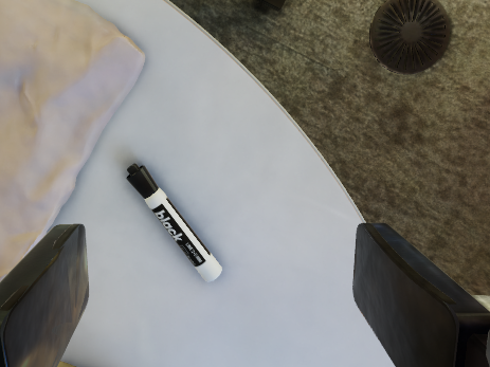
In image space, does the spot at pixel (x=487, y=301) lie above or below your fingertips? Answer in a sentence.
In the picture, the spot at pixel (x=487, y=301) is below the fingertips.
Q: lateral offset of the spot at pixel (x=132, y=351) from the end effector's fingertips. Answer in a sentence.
Centering the tool tip on the spot at pixel (x=132, y=351) calls for a sideways translation of 6.9cm left.
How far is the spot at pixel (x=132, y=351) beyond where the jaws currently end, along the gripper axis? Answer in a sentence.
The spot at pixel (x=132, y=351) lies ahead of the gripper tips, along the gripper axis, by 21.4cm.
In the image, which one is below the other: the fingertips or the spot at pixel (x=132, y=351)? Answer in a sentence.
The spot at pixel (x=132, y=351) appears below the fingertips in the image.
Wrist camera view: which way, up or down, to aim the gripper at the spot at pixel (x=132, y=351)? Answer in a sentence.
For the jaws to point directly at the spot at pixel (x=132, y=351), the camera frame direction is down.
